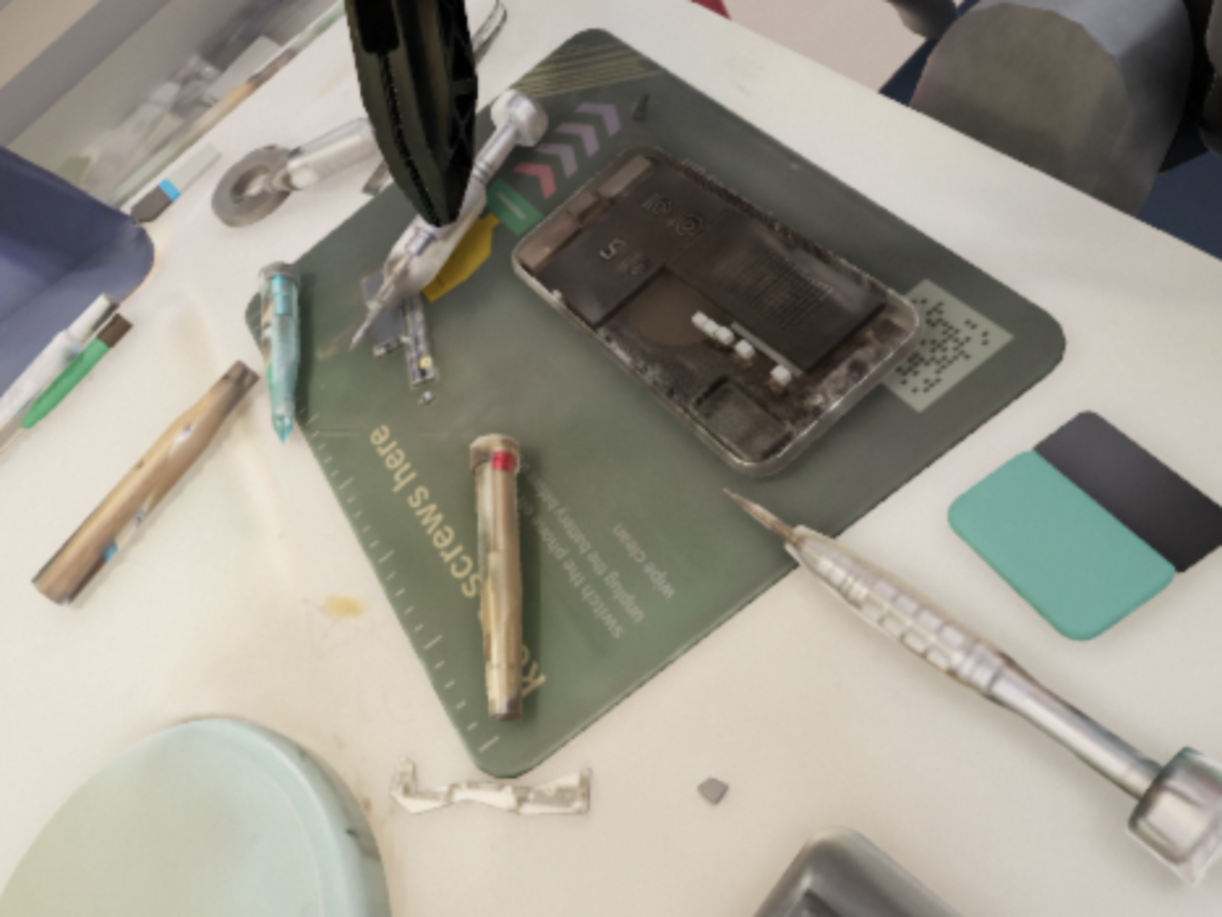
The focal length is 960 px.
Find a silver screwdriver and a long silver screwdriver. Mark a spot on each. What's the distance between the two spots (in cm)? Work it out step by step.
Silver screwdriver: at (406, 259), depth: about 37.0 cm
Long silver screwdriver: at (1194, 790), depth: about 18.2 cm
Gap across the image: about 21.1 cm
Depth gap = 37.0 - 18.2 = 18.8 cm
Total distance = sqrt(gap across the image^2 + depth gap^2) = sqrt(21.1^2 + 18.8^2) = 28.3 cm
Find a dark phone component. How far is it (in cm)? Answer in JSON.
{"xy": [693, 246], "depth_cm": 32.9}
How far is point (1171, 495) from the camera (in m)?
0.23
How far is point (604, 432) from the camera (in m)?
0.31
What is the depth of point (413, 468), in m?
0.34
